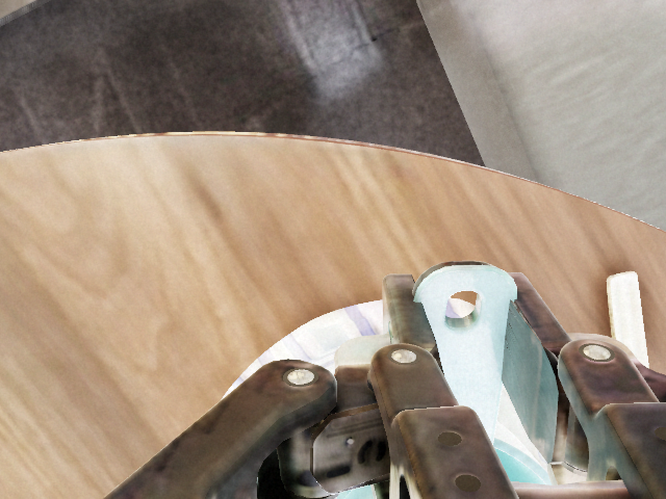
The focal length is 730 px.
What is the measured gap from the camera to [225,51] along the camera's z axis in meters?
1.271

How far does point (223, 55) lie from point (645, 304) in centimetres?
111.8

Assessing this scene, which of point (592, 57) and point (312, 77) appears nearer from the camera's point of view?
point (592, 57)

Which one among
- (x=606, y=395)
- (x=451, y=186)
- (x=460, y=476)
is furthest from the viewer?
(x=451, y=186)

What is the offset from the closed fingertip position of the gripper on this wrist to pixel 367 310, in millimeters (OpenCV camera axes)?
(-17, 3, 45)

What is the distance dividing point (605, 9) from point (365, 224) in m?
0.805

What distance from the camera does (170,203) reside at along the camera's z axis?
0.243 metres

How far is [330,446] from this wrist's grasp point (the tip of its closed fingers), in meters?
0.064

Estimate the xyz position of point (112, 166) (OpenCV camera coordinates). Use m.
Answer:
(-0.073, -0.027, 0.240)

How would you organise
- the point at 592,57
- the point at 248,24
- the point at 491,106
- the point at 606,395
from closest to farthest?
the point at 606,395 → the point at 592,57 → the point at 491,106 → the point at 248,24

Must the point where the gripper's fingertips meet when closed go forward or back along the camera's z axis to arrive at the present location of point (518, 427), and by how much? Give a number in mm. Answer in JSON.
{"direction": "forward", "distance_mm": 87}

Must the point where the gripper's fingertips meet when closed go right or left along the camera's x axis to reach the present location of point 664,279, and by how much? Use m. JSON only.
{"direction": "right", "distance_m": 0.088}

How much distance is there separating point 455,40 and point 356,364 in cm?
100.5

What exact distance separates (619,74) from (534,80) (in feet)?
0.361

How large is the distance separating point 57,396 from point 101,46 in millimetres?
1127

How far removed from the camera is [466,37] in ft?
3.298

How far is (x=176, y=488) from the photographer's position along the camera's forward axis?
3.72 inches

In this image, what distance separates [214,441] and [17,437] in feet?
0.603

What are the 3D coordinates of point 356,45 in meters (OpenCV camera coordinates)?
(0.041, -0.360, 1.280)

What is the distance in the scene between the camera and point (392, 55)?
4.219 ft

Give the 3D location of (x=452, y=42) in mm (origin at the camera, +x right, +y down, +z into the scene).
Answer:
(178, -311, 1091)

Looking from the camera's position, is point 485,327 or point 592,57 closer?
point 485,327

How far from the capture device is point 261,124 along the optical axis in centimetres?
129.7

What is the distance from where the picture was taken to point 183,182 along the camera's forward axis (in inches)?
9.52

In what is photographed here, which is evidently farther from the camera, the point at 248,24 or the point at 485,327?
the point at 248,24

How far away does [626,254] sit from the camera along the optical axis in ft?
0.833

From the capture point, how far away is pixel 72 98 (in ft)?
4.178
